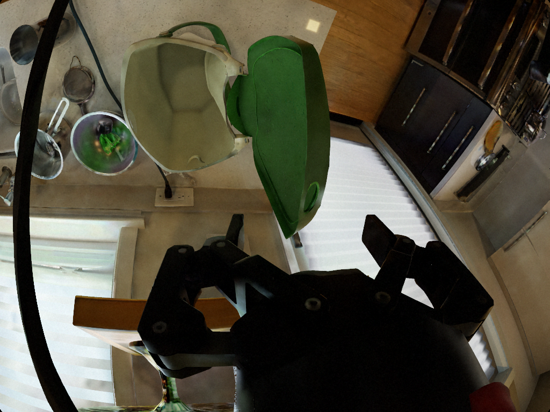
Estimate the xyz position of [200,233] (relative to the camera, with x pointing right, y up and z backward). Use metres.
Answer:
(-0.219, -0.081, -0.663)

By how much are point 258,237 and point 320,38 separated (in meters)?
0.59

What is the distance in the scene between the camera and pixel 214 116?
507 millimetres

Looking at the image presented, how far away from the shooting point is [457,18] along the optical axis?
0.79 m

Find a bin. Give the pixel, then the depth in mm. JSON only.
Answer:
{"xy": [266, 96], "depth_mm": 305}

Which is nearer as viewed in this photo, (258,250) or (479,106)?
(258,250)

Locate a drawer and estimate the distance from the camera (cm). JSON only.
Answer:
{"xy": [412, 98], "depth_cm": 136.7}

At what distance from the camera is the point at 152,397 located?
0.34m

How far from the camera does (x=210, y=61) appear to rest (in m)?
0.40

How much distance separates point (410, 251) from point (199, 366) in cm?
10.9

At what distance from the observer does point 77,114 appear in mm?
444

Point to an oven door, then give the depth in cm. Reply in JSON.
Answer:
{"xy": [491, 59], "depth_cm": 66.3}

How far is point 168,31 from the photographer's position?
25.4 centimetres

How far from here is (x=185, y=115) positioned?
53.6 centimetres

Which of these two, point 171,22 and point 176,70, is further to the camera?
point 176,70

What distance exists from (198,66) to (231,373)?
2.355 feet

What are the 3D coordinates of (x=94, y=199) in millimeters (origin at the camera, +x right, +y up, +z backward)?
(-573, 20, -596)

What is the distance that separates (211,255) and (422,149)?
1.65m

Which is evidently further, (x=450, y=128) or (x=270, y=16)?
(x=450, y=128)

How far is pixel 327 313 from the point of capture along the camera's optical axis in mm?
69
